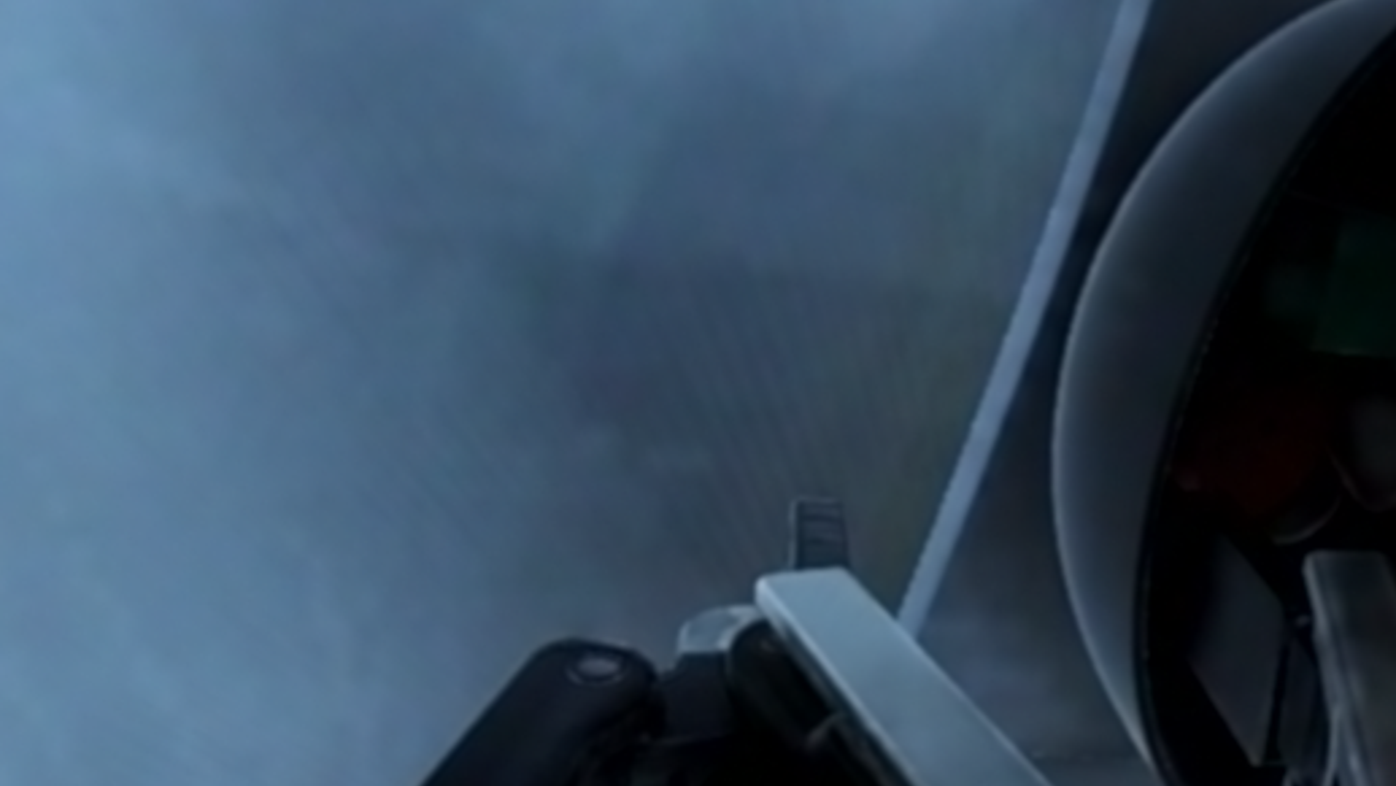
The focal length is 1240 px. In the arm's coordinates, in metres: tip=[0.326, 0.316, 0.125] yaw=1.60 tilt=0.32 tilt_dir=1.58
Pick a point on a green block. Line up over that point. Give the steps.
Green block: at (1321, 255)
Going straight down, the gripper lands at: (745, 296)
Gap right in the image: about 0.077 m
Gap up in the image: about 0.029 m
Image right, in the arm's axes = (cos(yaw), sin(yaw)) = (cos(1.60), sin(1.60)) = (-0.029, 1.000)
Image up, in the arm's axes = (-sin(yaw), cos(yaw)) = (-1.000, -0.029)
Move = gap right * image right + gap up * image up = 0.077 * (-0.029, 1.000) + 0.029 * (-1.000, -0.029) = (-0.031, 0.076) m
New position = tip + move = (0.326, 0.316) + (-0.031, 0.076) = (0.295, 0.392) m
Length of the move = sqrt((-0.031)^2 + 0.076^2) = 0.082 m
Already lined up (within 0.02 m)? 0.082 >= 0.02, so no
